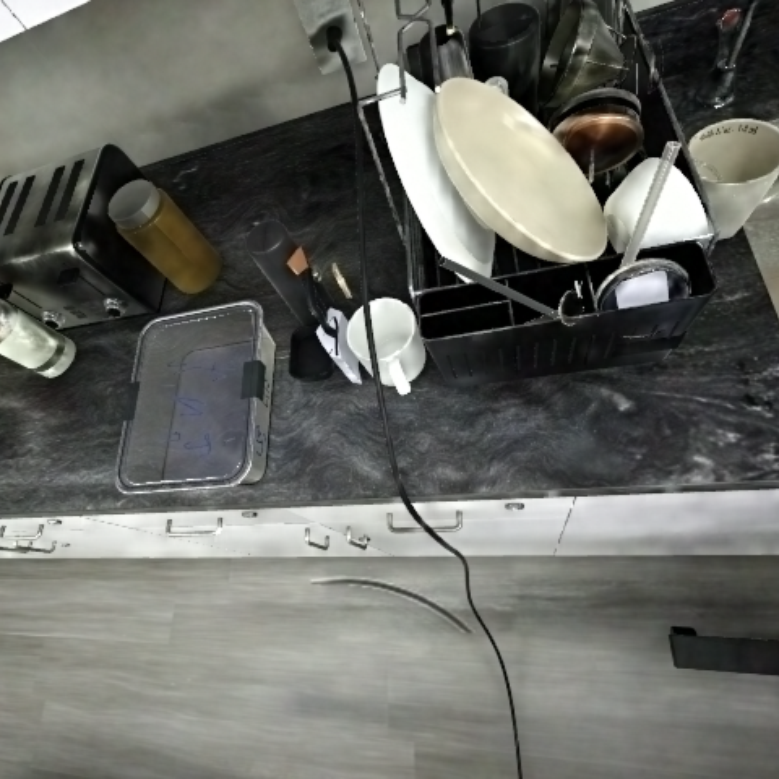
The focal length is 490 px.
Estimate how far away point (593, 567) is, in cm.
124.6
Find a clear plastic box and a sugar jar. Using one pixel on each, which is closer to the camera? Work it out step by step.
Clear plastic box: at (215, 414), depth ≈ 65.1 cm
Sugar jar: at (47, 344), depth ≈ 85.8 cm
Depths: 65.1 < 85.8
Answer: clear plastic box
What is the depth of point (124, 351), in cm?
87.4
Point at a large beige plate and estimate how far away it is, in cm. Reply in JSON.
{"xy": [505, 166], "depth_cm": 51.2}
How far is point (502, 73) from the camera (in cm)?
60.8
